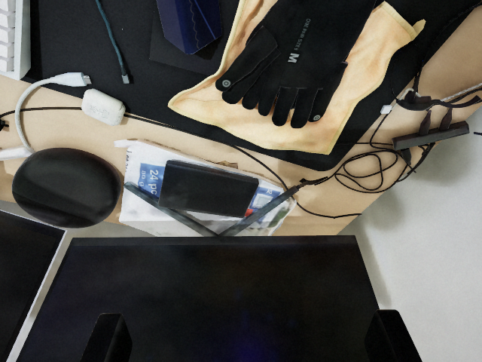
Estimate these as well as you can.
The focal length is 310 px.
1. How far ahead, along the approach direction, is the black gloves from the gripper fingers? Use a full sentence.
In the pointing direction, the distance still to close between the jaws and the black gloves is 32.9 centimetres.
2. In this wrist-cam shot, is the white cable located at (82, 81) on the left or the right side of the fingers? Use a full sentence.
The white cable located at (82, 81) lies to the gripper's left.
3. how far forward along the approach axis is the white case located at (93, 108) relative to the finger tips
Use a full sentence.
Projected onto the approach axis, the distance from the fingertips to the white case located at (93, 108) comes to 36.7 centimetres.
4. How far does the arm still need to advance before the fingertips are even with the white cable located at (82, 81)? Use a full sentence.
The remaining forward travel before the fingers are even with the white cable located at (82, 81) is 37.2 centimetres.
